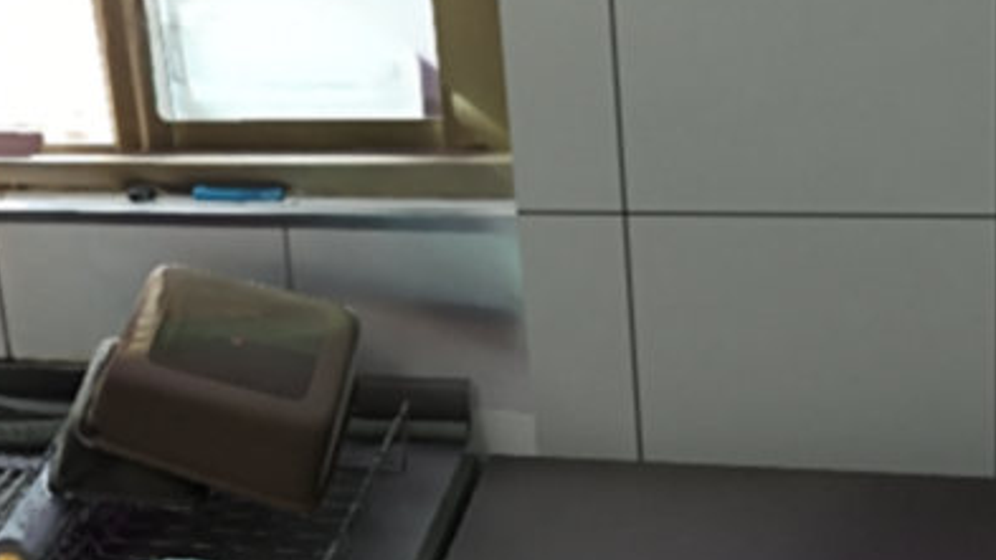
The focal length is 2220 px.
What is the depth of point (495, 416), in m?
2.242
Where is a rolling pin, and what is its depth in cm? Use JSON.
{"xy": [19, 533], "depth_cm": 198.9}
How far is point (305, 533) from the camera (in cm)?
209.8
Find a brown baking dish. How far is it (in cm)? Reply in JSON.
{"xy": [193, 386], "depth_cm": 198.0}
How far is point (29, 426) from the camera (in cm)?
232.7
